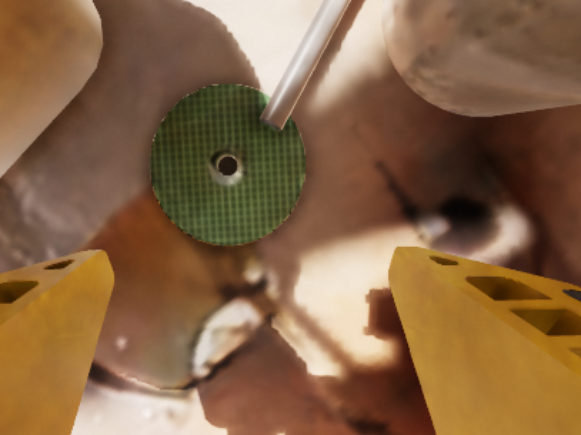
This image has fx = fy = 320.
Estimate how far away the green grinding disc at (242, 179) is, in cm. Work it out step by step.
Actual size ~ 7.3 cm
Edges: (169, 111), (285, 219)
Apparent size = sqrt((285 - 169)**2 + (219 - 111)**2) = 158 px
Depth = focal length * actual size / apparent size = 320 * 7.3 / 158 = 14.8 cm
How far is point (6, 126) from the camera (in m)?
0.116
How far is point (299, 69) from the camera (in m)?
0.136
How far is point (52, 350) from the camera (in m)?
0.072
